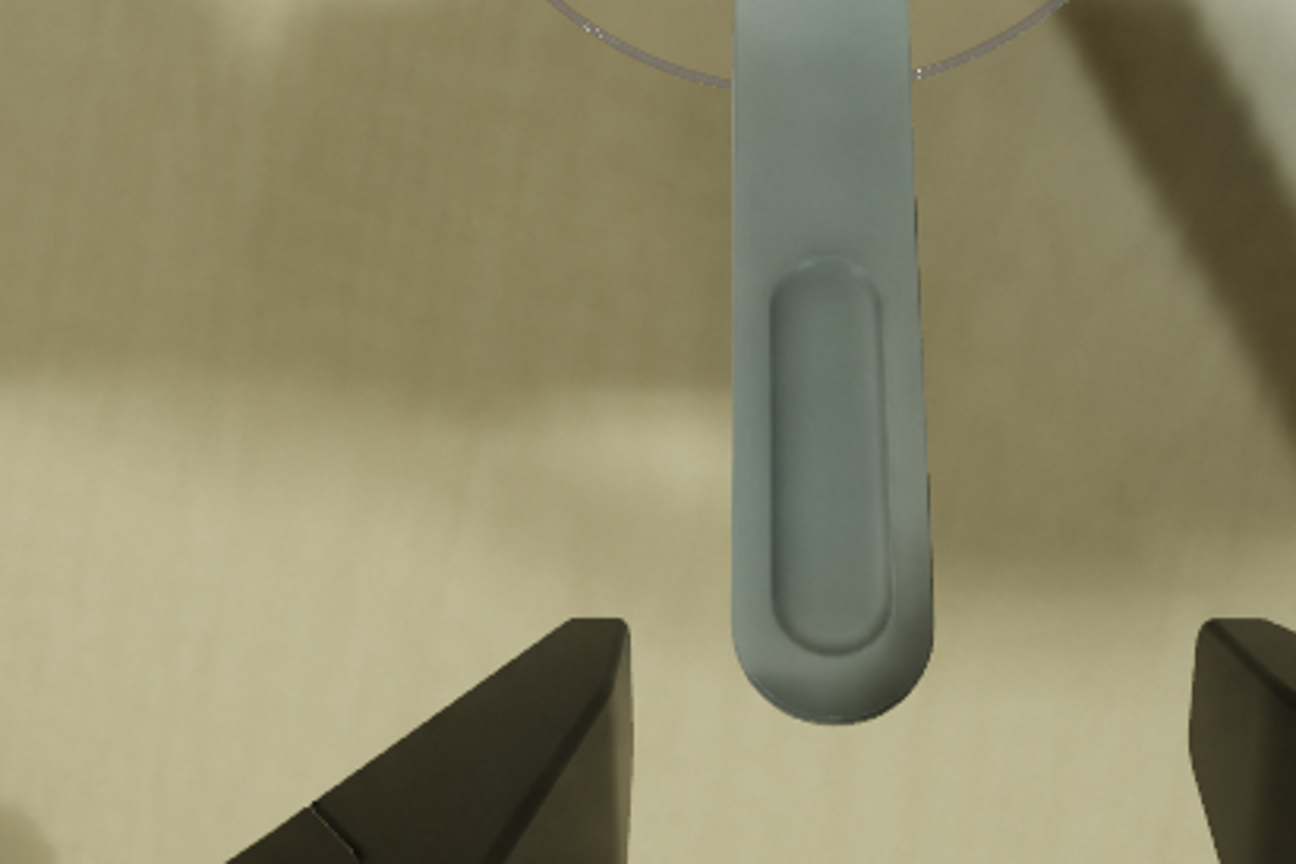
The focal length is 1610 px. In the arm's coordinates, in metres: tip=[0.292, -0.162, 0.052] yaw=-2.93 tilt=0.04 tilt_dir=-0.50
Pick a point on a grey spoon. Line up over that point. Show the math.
Grey spoon: at (837, 559)
Spot straight below the gripper: (870, 452)
Gap right in the image: about -0.004 m
Gap up in the image: about -0.008 m
Image right, in the arm's axes = (cos(yaw), sin(yaw)) = (cos(-2.93), sin(-2.93)) = (-0.978, -0.210)
Image up, in the arm's axes = (-sin(yaw), cos(yaw)) = (0.210, -0.978)
Move = gap right * image right + gap up * image up = -0.004 * (-0.978, -0.210) + (-0.008) * (0.210, -0.978) = (0.002, 0.009) m
Goal = tip + move = (0.292, -0.162) + (0.002, 0.009) = (0.294, -0.153) m
Length of the move = sqrt(0.002^2 + 0.009^2) = 0.009 m
Lined up to begin with (within 0.02 m)? 0.009 < 0.02, so yes
